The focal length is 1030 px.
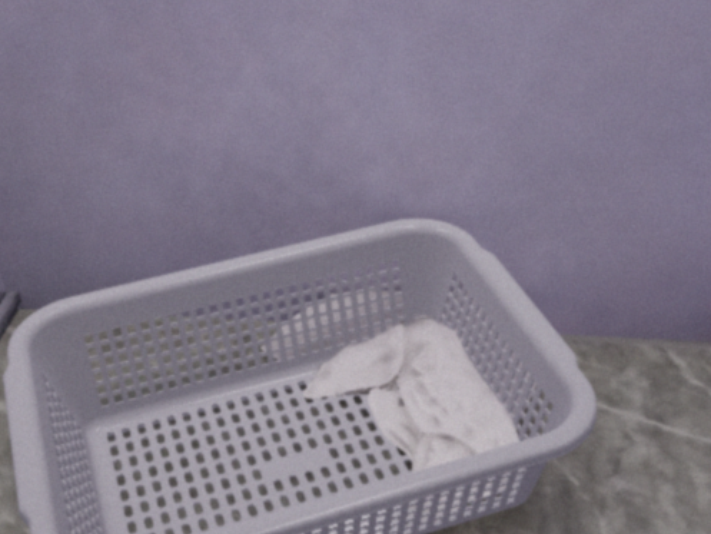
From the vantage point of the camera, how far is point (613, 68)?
2.429ft

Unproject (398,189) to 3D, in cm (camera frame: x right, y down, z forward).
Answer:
(3.4, -6.1, 82.2)

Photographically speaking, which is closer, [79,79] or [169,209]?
[79,79]

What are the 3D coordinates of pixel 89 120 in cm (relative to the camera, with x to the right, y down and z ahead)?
(-21.4, -11.8, 82.5)

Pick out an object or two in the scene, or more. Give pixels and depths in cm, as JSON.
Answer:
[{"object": "white cloth", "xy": [409, 397], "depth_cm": 77.2}, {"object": "plastic basket", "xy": [66, 415], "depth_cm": 74.2}]

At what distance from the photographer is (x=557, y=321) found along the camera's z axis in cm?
87.4

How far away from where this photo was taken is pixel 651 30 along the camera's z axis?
721mm

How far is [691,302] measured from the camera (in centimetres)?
84.4

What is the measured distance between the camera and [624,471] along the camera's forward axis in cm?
74.6

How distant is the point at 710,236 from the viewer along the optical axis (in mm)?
807

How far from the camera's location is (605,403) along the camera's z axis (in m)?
0.802

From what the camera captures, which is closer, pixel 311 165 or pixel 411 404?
pixel 411 404

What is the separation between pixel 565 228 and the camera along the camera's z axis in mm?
821

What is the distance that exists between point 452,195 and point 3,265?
415 millimetres

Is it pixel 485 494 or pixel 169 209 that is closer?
pixel 485 494

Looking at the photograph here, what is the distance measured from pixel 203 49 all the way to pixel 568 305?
0.362 metres

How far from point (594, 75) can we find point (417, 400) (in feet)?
0.876

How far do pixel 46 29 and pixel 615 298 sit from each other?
50.0 cm
